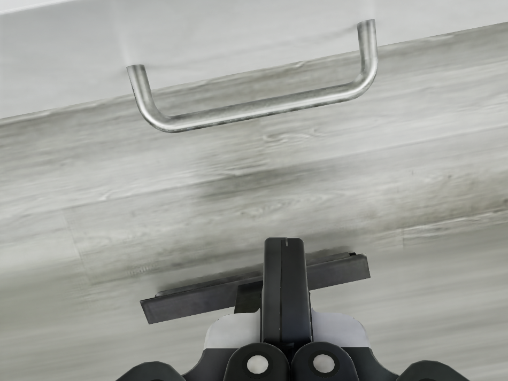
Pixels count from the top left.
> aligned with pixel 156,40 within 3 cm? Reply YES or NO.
NO.
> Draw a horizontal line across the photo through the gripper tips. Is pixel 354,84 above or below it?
Above.
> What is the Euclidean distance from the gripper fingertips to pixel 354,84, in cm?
About 9.2 cm.
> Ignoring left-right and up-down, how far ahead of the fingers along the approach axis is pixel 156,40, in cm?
About 5.0 cm.
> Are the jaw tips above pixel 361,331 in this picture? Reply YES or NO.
YES.
